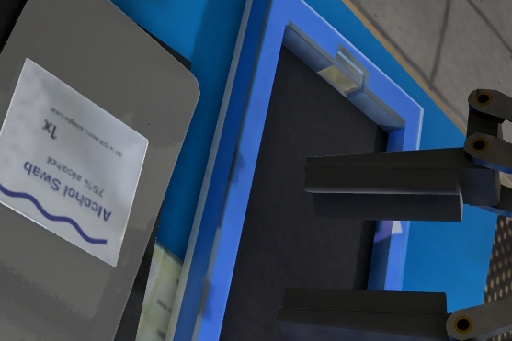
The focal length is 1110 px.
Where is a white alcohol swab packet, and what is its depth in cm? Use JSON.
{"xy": [72, 193], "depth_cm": 35.4}
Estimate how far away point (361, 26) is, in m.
0.523
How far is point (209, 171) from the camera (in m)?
0.413
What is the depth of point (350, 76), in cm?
48.1
